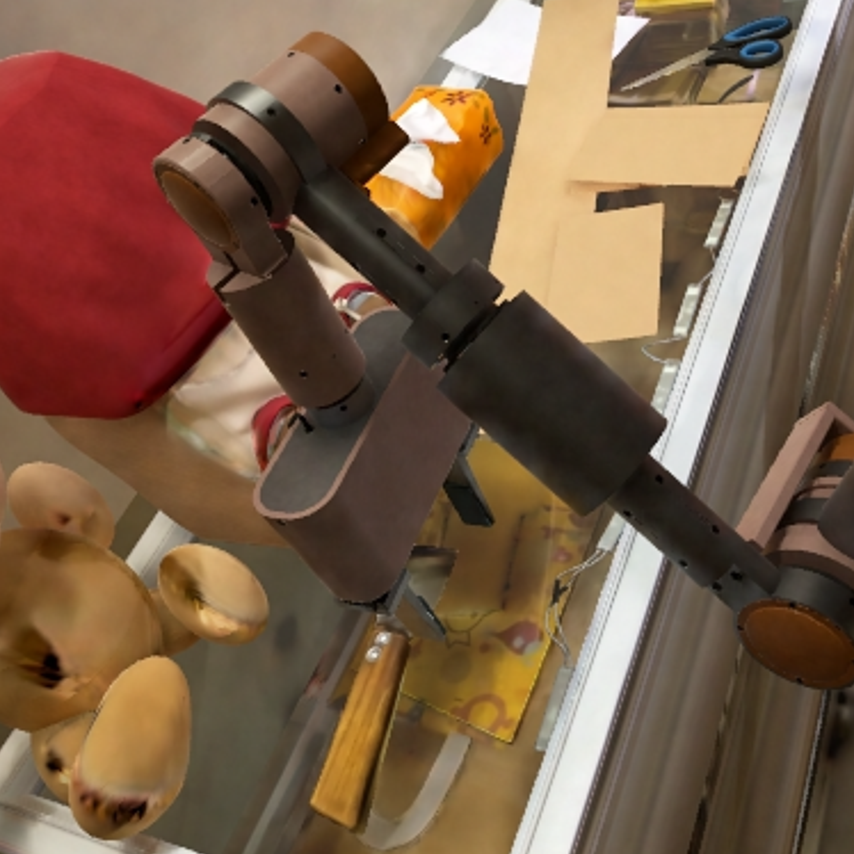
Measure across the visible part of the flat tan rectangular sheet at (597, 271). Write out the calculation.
Real span ≈ 10.8 cm
Edge pixels: (552, 269), (659, 274)
Span in the image = √((659 - 552)² + (274 - 269)²) = 107 px
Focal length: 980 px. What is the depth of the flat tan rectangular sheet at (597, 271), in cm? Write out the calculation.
Distance from the camera = focal length × real span / span in the image = 980 × 10.8 / 107 = 98.9 cm
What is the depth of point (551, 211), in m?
1.034
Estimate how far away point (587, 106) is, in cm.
114.1
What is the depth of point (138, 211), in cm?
69.1
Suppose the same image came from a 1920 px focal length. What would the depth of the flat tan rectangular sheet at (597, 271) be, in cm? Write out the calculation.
Distance from the camera = focal length × real span / span in the image = 1920 × 10.8 / 107 = 193.8 cm
